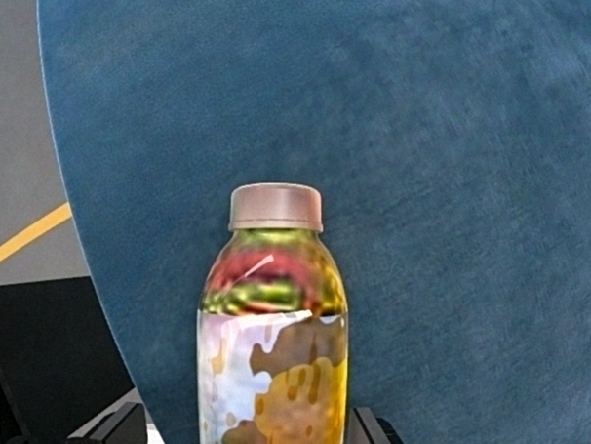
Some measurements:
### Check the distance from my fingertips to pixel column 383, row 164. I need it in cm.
Approx. 13.9 cm

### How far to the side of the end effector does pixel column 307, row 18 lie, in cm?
Right: 3.1 cm

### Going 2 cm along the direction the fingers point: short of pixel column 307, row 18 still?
Yes

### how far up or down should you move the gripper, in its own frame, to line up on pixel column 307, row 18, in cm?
Up: 21.0 cm

